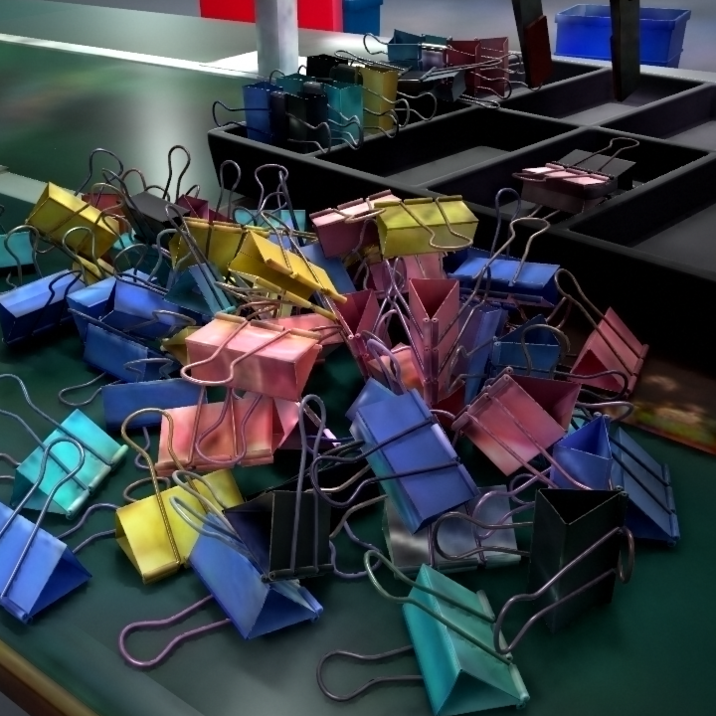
Q: Can you tell how far the blue clip at (214, 556) is from the camera?
a: 354 millimetres b: 197 millimetres c: 634 millimetres d: 1135 millimetres
A: a: 354 millimetres
Q: How far is the yellow clip at (68, 214) from me, looking through this camera?
a: 578 millimetres b: 1150 millimetres
A: a: 578 millimetres
Q: Figure out whether the teal binder clip at (107, 448) or point (332, 682) is nearer the camera.
a: point (332, 682) b: the teal binder clip at (107, 448)
A: a: point (332, 682)
Q: Which is more close to camera, point (441, 373) or point (611, 658)?
a: point (441, 373) b: point (611, 658)
A: b: point (611, 658)
Q: Point (285, 214) — depth?
a: 330 millimetres b: 650 millimetres c: 85 millimetres d: 168 millimetres
A: b: 650 millimetres
Q: Would you say point (396, 413) sits under 600 millimetres away from the camera?
a: Yes b: No
A: a: Yes
